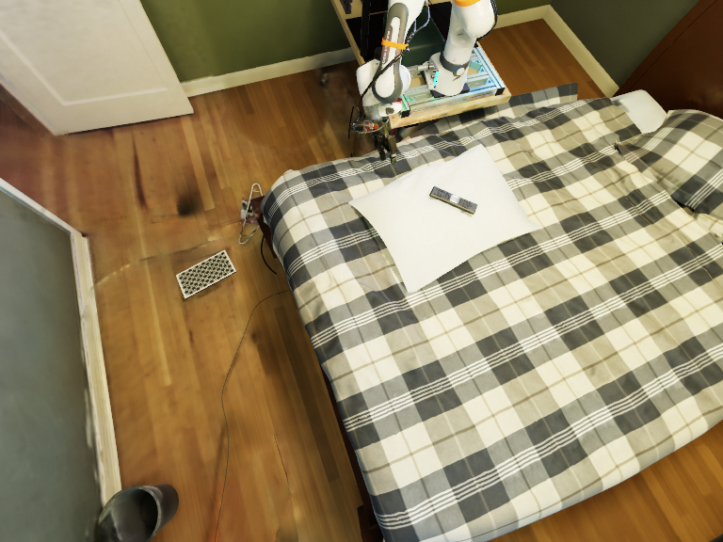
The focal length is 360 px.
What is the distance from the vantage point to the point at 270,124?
2433 mm

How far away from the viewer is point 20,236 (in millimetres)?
1584

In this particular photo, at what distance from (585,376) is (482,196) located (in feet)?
2.493

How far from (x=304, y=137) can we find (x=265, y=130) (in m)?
0.269

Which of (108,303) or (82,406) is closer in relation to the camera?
(82,406)

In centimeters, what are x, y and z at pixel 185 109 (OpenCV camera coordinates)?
(-116.0, -106.7, 235.1)

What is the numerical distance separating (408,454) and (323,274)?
0.672m

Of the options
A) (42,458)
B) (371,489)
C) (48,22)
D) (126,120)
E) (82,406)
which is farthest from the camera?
(126,120)

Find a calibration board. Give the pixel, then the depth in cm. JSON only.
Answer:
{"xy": [202, 274], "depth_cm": 197.6}

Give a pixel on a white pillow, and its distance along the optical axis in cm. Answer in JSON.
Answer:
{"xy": [409, 219], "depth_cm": 135.1}

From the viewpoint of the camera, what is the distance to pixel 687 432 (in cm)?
122.0

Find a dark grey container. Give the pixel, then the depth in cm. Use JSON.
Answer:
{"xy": [154, 507], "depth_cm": 159.4}

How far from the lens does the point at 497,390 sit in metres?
1.224

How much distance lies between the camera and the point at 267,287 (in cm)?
200.4

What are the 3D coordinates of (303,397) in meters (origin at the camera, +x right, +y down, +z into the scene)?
(-0.293, 0.640, 1.799)

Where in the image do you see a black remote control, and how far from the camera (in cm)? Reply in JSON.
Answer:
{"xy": [459, 201], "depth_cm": 136.6}

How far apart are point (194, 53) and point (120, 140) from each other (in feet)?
2.428

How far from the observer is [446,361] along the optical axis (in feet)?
4.118

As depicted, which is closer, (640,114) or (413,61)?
(413,61)

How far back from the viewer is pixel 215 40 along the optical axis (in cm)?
223.6

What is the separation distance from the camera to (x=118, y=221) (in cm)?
211.0
